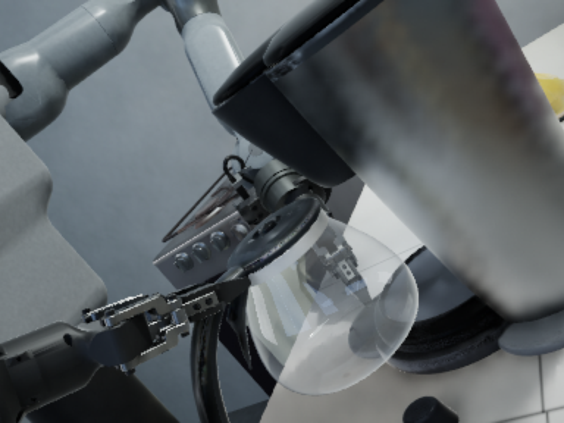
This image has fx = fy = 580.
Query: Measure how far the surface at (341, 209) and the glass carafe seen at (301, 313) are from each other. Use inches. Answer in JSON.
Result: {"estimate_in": 35.4}
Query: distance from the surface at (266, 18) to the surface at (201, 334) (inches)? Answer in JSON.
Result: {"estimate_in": 53.5}
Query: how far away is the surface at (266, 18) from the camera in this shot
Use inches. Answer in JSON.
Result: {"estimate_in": 64.3}
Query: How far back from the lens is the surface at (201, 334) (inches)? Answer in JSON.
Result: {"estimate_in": 17.1}
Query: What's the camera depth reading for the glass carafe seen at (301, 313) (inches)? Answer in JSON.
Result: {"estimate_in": 17.4}
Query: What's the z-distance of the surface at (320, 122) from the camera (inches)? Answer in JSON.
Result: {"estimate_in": 15.8}
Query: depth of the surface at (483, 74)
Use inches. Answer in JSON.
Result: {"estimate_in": 14.8}
